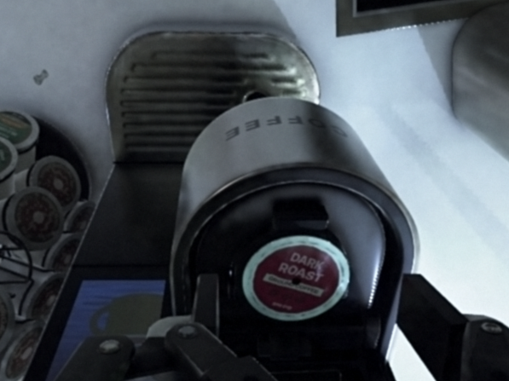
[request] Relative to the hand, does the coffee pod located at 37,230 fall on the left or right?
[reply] left
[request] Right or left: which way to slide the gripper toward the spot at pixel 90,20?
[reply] left
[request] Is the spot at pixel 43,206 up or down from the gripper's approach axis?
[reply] down
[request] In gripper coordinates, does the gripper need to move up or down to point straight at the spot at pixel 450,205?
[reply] down
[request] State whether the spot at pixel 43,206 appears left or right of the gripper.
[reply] left
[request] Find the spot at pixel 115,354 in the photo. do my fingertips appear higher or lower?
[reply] higher
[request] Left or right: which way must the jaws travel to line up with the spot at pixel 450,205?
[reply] right
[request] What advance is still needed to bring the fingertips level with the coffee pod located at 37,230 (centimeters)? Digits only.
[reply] 20.1
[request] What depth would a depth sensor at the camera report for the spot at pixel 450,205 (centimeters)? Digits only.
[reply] 55.4
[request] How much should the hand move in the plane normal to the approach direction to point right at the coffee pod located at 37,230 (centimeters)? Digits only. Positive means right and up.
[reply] -17.6, -3.9
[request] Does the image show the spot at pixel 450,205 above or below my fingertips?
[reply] above
